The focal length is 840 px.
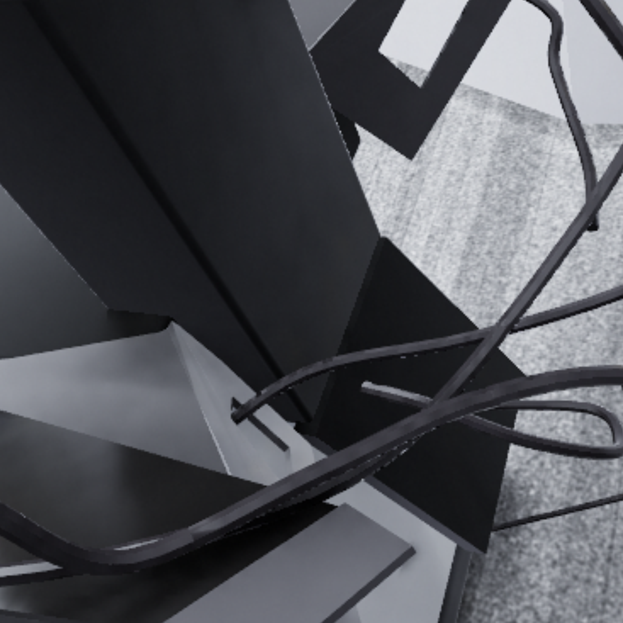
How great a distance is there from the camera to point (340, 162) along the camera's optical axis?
1.302ft

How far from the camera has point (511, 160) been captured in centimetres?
121.0

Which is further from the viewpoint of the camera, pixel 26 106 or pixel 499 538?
pixel 499 538

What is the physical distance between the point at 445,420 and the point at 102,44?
14.7cm

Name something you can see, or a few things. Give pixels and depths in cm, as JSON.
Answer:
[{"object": "black wires", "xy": [36, 544], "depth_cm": 15.5}]

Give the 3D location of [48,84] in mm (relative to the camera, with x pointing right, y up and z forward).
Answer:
(-76, 66, 245)

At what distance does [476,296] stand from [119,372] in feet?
2.70

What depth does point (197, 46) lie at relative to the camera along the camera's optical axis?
28.6cm

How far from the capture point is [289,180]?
35.3 cm

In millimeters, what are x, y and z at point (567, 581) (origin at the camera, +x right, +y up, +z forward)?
(261, -275, 851)

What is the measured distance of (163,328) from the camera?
346 mm

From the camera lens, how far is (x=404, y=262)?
45.7cm

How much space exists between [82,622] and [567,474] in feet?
2.66

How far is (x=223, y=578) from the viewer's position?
181 millimetres

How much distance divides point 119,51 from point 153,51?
17mm

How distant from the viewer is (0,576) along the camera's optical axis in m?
0.17

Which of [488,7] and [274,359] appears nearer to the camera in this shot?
[274,359]
